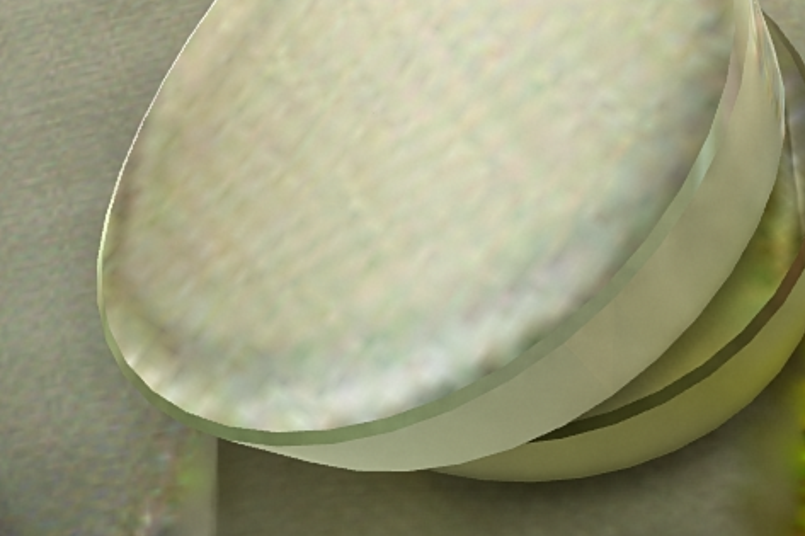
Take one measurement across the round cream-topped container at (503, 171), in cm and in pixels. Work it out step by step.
True size ≈ 6.0 cm
Edge pixels: (121, 171), (777, 171)
Size in pixels = 777 - 121 = 656 px
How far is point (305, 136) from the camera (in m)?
0.145
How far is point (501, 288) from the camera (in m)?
0.130
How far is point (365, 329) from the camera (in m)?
0.133
